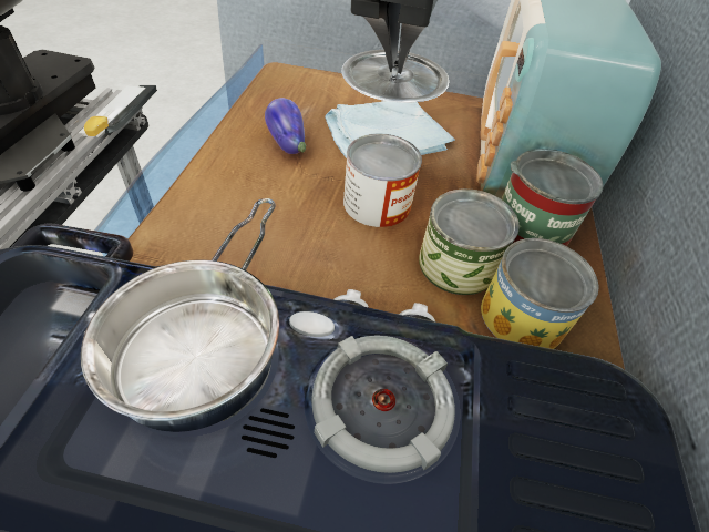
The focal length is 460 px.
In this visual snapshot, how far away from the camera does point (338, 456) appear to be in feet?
0.798

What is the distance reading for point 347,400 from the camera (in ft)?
0.865

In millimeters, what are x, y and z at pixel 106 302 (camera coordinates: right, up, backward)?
(-135, -20, -249)

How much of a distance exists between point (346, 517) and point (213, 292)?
15.1cm

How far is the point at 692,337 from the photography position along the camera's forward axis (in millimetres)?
290

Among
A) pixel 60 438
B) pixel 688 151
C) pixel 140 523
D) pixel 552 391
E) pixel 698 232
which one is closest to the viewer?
pixel 140 523

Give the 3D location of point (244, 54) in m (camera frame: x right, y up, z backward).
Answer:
(-0.172, 0.329, -0.712)

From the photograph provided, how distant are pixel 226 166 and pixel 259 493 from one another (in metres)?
0.327

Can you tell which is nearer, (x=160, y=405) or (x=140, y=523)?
(x=140, y=523)

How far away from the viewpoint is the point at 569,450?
0.252 metres

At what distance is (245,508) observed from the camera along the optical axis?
22.5cm

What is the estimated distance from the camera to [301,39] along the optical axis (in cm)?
67.9

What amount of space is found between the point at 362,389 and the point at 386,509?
0.064 metres

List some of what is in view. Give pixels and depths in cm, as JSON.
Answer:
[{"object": "yellow pineapple can", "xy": [544, 324], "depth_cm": 31.5}, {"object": "silver pan", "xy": [184, 327], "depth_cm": 27.6}, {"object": "purple eggplant", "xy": [279, 116], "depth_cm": 46.8}, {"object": "silver lid", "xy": [387, 85], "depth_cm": 41.0}]

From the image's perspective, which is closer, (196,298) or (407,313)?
(196,298)

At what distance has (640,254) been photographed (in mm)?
370

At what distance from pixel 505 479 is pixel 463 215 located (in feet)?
0.652

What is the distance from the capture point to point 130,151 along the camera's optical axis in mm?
607
